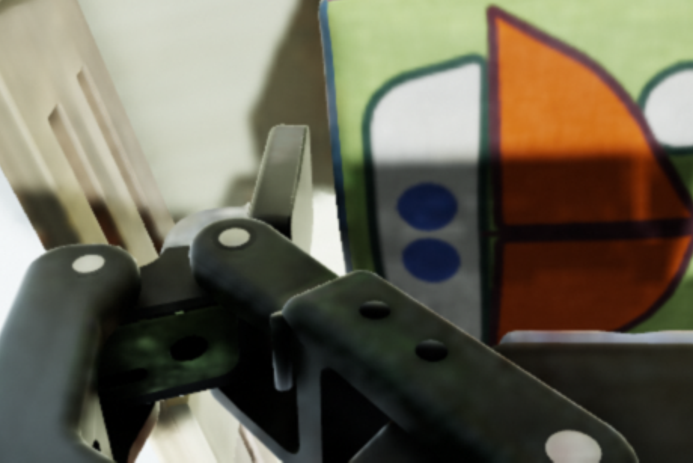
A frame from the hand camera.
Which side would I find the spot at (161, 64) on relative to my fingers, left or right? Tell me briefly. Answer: My answer: left.
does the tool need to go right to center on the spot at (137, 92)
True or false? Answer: false
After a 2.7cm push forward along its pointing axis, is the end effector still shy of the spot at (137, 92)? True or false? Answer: true
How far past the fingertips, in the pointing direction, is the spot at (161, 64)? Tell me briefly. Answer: Around 4.1cm forward.
